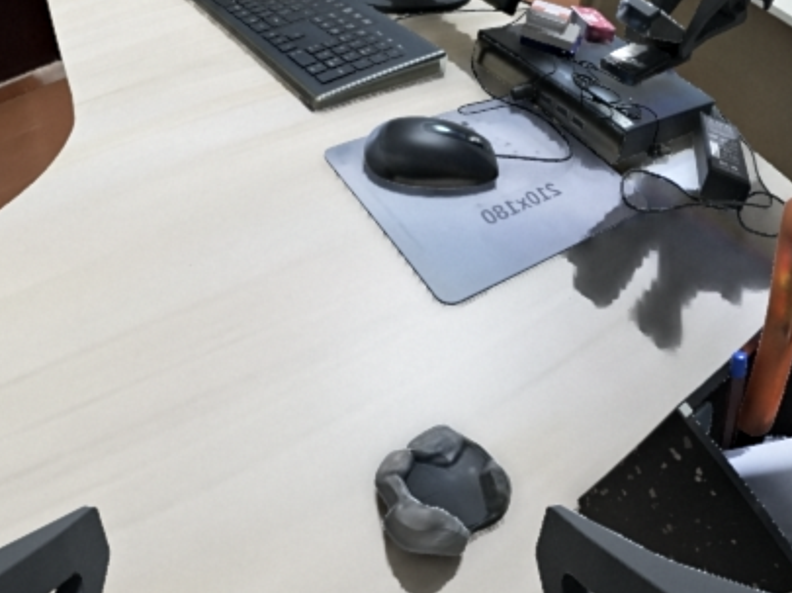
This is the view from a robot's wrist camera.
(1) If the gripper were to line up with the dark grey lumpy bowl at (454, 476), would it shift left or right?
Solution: Right
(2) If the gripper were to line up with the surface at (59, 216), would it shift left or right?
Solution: Left
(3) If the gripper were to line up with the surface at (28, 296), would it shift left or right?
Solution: Left
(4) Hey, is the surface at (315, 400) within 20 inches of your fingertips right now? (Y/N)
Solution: Y
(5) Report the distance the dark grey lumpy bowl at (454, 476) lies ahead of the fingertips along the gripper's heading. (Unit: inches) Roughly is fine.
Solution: ~5 inches
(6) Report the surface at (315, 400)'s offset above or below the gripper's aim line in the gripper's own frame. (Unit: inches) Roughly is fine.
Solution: Down 3 inches
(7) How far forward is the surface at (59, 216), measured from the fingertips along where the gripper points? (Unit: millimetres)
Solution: ~309 millimetres
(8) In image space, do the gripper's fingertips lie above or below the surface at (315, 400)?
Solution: Below
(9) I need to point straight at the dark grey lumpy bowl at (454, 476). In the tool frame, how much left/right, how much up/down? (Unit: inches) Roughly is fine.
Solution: Right 3 inches / down 4 inches
